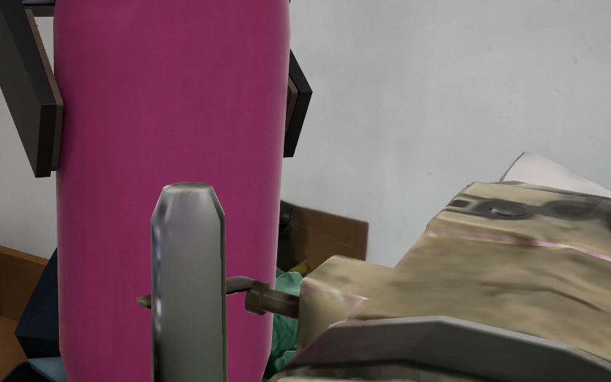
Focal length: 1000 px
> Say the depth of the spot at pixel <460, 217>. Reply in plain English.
Measured from the camera, the spot at pixel <460, 217> is 0.185 metres away.
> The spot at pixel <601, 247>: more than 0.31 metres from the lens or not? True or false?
False.
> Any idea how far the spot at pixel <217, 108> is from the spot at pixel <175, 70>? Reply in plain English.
The Euclidean distance from the spot at pixel <217, 108> to the spot at pixel <175, 70> measures 0.015 metres.
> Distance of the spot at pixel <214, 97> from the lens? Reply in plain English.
Judging by eye, the spot at pixel <214, 97> is 0.257 metres from the camera.
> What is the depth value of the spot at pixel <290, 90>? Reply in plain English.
The spot at pixel <290, 90> sits 0.294 metres from the camera.
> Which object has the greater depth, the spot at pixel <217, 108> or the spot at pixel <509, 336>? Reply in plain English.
Out of the spot at pixel <217, 108> and the spot at pixel <509, 336>, the one further from the camera is the spot at pixel <217, 108>.
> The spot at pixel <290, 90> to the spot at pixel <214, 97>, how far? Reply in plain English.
The distance of the spot at pixel <290, 90> from the spot at pixel <214, 97> is about 0.042 metres.
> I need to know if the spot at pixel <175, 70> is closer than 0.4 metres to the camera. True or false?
True.
